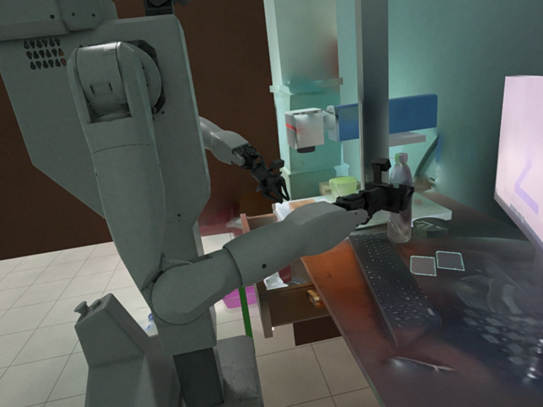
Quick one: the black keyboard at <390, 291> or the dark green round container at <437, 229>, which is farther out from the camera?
the dark green round container
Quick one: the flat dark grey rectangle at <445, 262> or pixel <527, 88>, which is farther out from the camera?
the flat dark grey rectangle at <445, 262>
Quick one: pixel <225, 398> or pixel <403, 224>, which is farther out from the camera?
pixel <225, 398>
